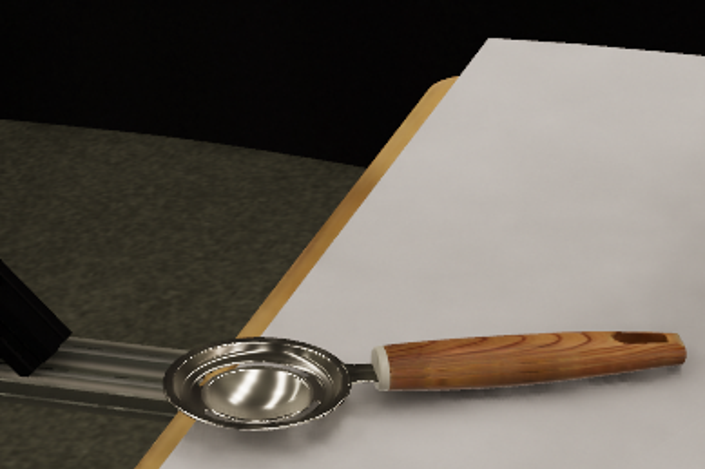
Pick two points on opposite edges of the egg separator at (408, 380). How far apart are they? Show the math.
Actual size ≈ 16.5 cm
Edges: (163, 385), (588, 378)
Apparent size = √((588 - 163)² + (385 - 378)²) = 425 px
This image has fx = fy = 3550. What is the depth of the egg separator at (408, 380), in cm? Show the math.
Distance from the camera = focal length · actual size / apparent size = 3550 · 16.5 / 425 = 137.8 cm
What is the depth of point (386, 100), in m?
2.97
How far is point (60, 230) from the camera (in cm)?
292.1
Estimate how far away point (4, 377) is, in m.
2.65
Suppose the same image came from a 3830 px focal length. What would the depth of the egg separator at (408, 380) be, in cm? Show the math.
Distance from the camera = focal length · actual size / apparent size = 3830 · 16.5 / 425 = 148.7 cm
